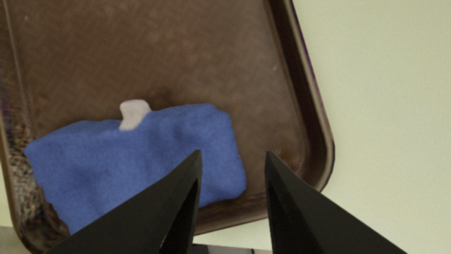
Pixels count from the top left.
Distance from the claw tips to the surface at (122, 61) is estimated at 190 millimeters.
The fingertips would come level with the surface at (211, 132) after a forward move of 73 millimeters.
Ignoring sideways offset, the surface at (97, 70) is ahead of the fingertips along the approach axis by 139 millimeters.
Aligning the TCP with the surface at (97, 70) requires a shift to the left.
